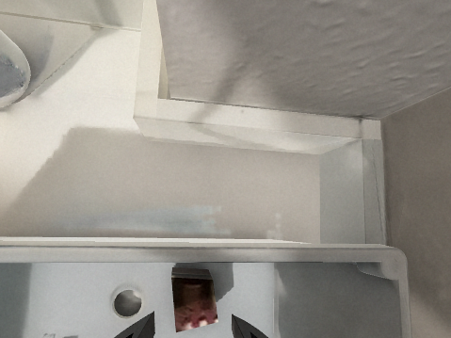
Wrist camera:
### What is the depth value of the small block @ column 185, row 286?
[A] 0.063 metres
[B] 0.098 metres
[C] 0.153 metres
C

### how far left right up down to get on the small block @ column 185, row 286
left 0.007 metres, up 0.010 metres

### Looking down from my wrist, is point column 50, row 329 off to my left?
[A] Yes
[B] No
A

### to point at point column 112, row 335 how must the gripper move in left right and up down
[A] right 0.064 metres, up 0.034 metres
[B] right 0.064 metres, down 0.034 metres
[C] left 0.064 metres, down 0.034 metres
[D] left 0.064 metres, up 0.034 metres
C

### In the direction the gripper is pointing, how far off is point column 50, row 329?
0.021 metres

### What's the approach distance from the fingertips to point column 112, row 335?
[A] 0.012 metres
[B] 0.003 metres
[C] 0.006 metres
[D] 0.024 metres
D

